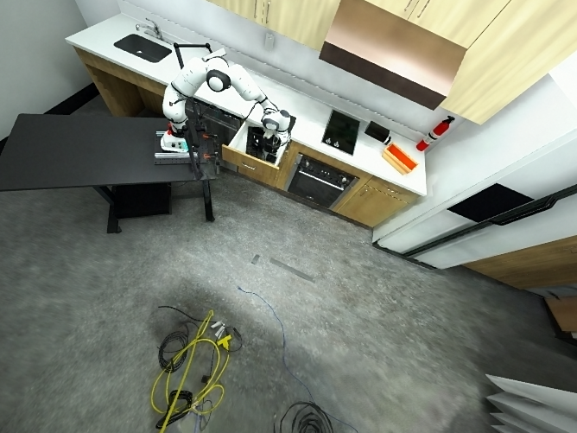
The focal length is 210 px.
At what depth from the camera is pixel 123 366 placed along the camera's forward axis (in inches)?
58.36

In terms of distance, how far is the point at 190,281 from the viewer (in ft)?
5.947

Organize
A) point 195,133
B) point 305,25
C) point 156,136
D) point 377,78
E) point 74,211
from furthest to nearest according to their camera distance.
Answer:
point 74,211, point 156,136, point 305,25, point 377,78, point 195,133

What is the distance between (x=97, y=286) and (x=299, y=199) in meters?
1.999

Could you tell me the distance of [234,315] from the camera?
1.785 metres

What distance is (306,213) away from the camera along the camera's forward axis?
2398 mm

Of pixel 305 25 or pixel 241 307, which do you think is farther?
pixel 241 307

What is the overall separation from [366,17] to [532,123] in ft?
3.716

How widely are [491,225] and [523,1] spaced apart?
51.88 inches

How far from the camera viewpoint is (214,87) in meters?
1.046

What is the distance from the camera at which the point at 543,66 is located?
112.1 centimetres

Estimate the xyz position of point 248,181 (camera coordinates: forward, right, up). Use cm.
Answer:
(239.7, -46.6, 42.4)

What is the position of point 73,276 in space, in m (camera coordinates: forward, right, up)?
(1.623, -1.697, -0.472)

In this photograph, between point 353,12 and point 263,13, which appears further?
point 263,13

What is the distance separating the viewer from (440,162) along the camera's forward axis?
1831 mm

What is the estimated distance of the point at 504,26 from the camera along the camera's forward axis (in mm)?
1042

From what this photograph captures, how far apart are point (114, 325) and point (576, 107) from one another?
3107 millimetres
